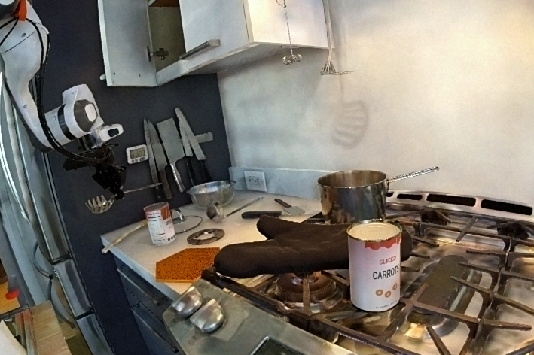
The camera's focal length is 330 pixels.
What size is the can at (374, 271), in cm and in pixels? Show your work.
Actual size: about 13.4 cm
Edge pixels: (374, 218), (374, 313)
Apparent size = 313 - 218 = 95 px
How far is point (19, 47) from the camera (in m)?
0.45
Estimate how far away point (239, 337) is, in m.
0.47
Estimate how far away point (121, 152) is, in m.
1.12
